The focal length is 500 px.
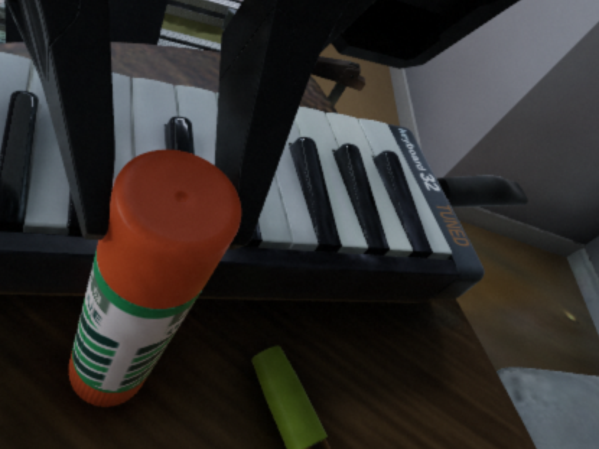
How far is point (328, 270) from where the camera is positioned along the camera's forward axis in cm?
18.5

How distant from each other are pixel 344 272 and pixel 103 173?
116 millimetres

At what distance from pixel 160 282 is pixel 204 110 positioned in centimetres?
13.1

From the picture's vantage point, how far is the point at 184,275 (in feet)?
0.31

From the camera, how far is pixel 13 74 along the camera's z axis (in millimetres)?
177

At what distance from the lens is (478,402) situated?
0.752ft

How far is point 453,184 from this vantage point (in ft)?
0.88

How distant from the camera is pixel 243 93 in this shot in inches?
4.42

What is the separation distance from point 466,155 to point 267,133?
1778 millimetres

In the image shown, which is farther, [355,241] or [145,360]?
[355,241]

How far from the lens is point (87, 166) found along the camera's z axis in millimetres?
88

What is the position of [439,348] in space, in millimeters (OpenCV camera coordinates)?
(64, 58, 239)

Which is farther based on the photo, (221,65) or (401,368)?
(401,368)

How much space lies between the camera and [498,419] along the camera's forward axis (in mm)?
228

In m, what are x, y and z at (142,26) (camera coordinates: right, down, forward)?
(-0.154, -0.194, 0.469)

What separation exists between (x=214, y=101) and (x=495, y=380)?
182 millimetres

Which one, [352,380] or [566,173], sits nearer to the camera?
[352,380]

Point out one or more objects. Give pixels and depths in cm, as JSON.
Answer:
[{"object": "glue stick", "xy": [110, 339], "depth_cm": 11.8}, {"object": "black bar", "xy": [503, 197], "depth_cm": 27.8}]
